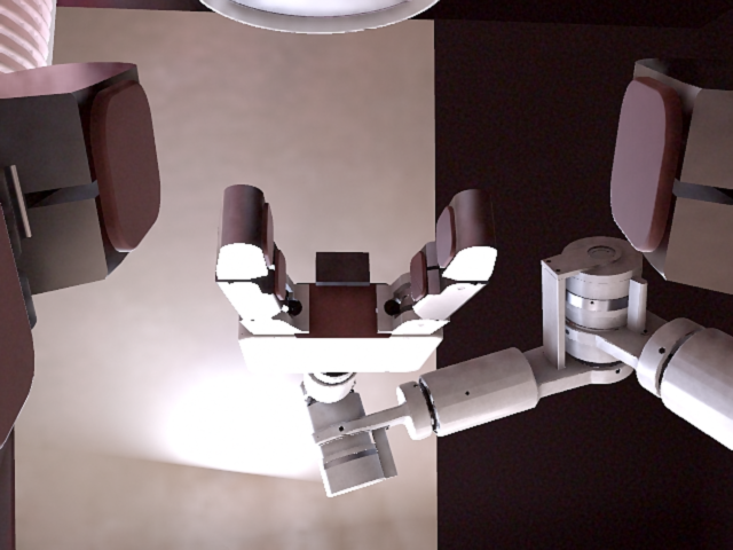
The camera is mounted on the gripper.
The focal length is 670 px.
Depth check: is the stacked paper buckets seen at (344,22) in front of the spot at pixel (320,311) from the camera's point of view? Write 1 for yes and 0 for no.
1
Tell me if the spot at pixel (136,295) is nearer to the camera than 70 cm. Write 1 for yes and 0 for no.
0
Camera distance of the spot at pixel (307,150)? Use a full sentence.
The spot at pixel (307,150) lies at roughly 94 cm from the camera.
